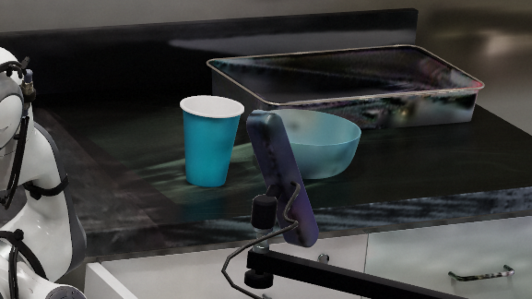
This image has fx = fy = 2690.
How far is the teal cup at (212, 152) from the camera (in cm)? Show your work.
Physical span ≈ 13.9 cm
Edge pixels: (212, 95), (212, 187)
Span in the image = 187 − 95 = 92 px
Depth = focal length × physical span / span in the image = 2690 × 13.9 / 92 = 406.4 cm
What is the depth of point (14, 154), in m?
3.176
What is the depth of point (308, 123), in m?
4.184
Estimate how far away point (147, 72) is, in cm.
443.6
